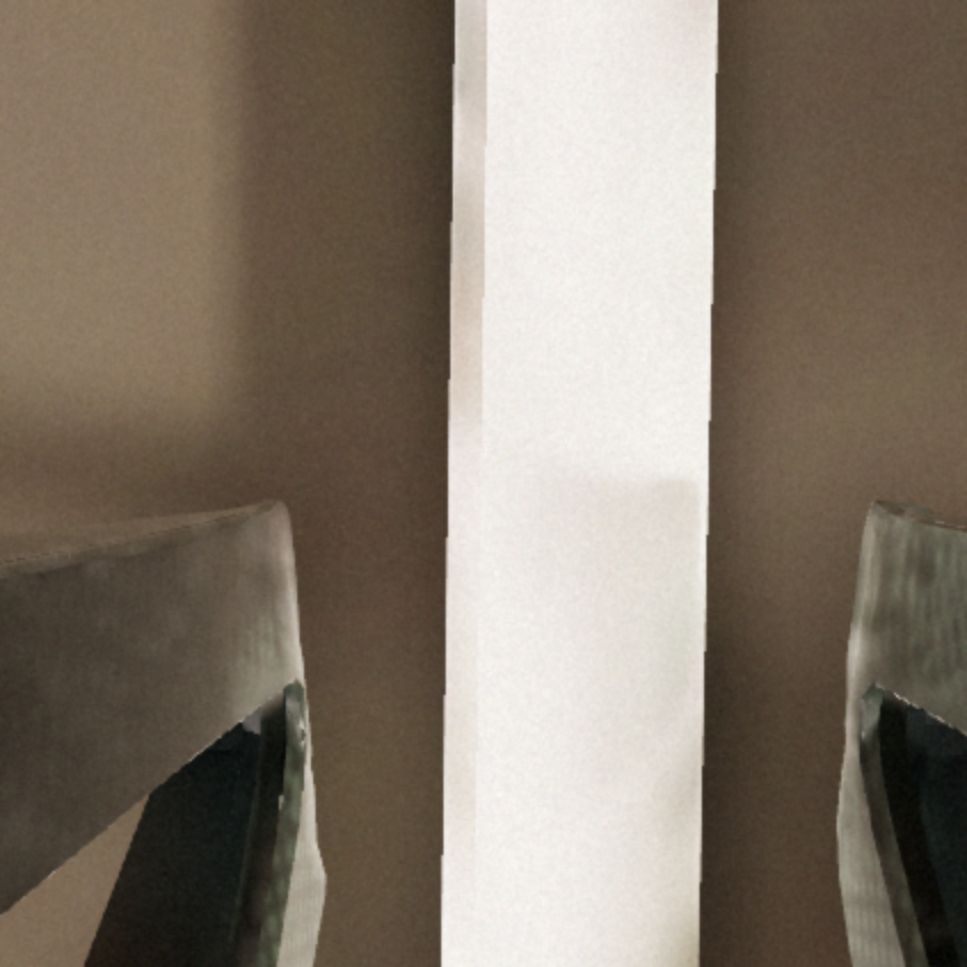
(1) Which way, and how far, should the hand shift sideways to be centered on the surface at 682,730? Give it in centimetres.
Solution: 0.9 centimeters right
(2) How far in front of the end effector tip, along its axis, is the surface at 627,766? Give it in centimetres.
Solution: 0.6 centimeters
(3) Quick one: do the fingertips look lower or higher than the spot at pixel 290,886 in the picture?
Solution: higher
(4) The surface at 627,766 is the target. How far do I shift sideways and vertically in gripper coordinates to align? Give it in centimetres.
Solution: 0.5 centimeters right / 1.5 centimeters down
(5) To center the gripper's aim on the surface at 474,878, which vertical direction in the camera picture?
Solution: down
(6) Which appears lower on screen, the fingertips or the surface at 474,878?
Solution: the surface at 474,878
